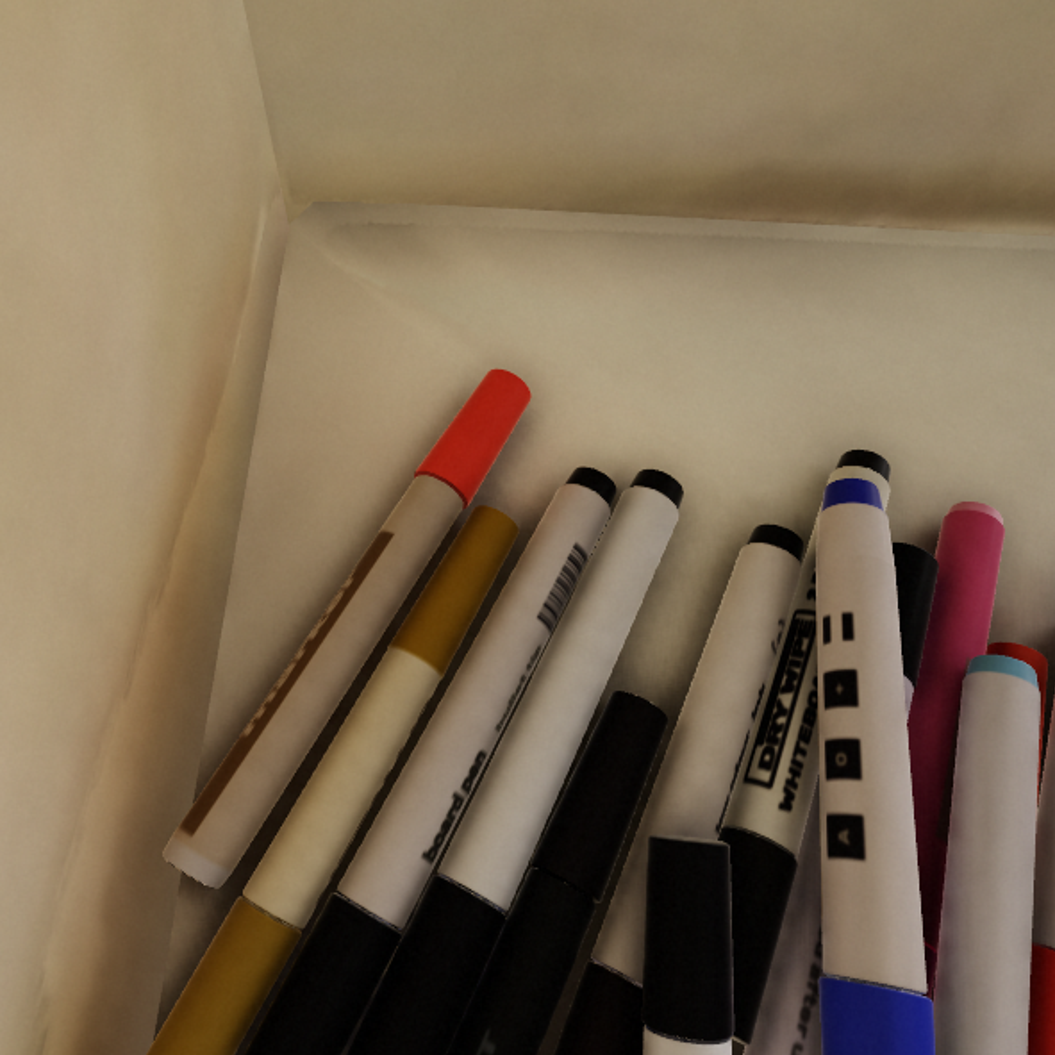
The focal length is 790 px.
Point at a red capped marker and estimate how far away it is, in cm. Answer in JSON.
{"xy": [249, 759], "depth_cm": 15.9}
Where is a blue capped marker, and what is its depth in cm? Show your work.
Location: (873, 809)
Endpoints: (853, 478), (875, 985)
Span in pixels = sqrt((875 - 853)^2 + (985 - 478)^2) = 507 px
True span ≈ 10.1 cm
Depth = focal length * true span / span in pixels = 790 * 10.1 / 507 = 15.7 cm
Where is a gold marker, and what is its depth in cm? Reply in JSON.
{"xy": [282, 893], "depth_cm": 14.8}
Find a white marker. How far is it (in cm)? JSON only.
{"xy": [979, 964], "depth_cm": 14.3}
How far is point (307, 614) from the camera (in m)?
0.190
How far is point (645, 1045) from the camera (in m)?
0.137
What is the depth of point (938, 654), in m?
0.188
